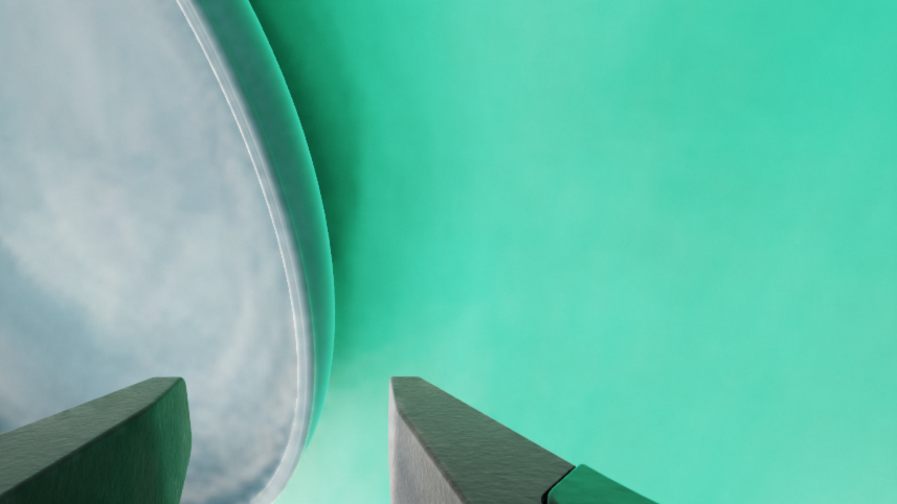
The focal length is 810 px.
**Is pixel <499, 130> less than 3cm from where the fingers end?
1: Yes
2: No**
2

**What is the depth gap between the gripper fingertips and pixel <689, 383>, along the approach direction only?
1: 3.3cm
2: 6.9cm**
1

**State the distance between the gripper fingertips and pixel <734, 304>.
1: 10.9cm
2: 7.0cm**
2

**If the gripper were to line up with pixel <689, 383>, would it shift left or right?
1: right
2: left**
1

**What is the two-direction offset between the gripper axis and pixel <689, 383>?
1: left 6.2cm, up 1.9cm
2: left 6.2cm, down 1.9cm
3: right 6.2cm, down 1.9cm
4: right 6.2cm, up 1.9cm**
3

